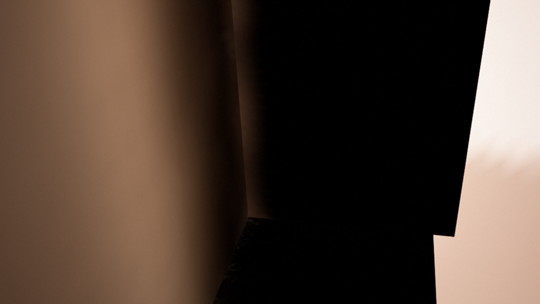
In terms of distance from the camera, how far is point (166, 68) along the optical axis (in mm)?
891

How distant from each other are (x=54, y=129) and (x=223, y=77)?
0.618m

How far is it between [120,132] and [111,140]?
27 millimetres

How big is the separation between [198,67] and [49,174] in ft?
1.564

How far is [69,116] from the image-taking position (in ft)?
2.077

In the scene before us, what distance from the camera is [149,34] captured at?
82.1 centimetres

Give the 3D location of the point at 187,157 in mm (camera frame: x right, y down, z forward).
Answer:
(-147, 9, 1015)

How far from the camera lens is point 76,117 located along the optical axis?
64.6cm

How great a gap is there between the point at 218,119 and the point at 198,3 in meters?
0.260

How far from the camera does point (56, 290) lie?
632 millimetres

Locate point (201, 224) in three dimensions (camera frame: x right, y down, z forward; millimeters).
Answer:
(-135, 143, 1118)

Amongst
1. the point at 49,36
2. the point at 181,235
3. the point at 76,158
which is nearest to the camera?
the point at 49,36

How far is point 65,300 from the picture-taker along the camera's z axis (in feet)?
2.133

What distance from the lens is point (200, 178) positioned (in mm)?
1092

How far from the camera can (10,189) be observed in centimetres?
54.2

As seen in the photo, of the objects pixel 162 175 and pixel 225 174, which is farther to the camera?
pixel 225 174

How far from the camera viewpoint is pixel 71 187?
0.647m

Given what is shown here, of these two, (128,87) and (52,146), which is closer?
(52,146)

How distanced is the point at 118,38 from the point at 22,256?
0.303 meters

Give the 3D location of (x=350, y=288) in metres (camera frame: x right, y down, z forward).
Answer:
(0.178, 0.303, 1.253)

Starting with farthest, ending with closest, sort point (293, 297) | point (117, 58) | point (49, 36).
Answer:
1. point (293, 297)
2. point (117, 58)
3. point (49, 36)

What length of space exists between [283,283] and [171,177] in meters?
0.462

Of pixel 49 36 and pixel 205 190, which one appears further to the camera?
pixel 205 190
